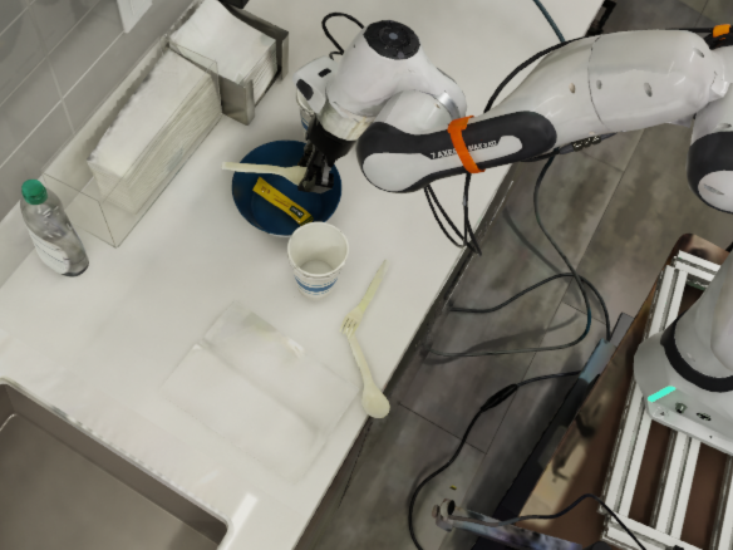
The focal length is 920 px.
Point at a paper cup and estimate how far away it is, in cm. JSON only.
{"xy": [311, 256], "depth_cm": 143.8}
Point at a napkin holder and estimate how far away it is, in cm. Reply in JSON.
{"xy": [148, 183], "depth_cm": 146.4}
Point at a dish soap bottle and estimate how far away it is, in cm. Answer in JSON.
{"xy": [60, 239], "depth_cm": 132.6}
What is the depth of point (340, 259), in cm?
138.9
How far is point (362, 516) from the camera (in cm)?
210.7
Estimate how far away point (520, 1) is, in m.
1.765
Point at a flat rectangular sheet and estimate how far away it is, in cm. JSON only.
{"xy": [236, 382], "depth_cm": 136.3}
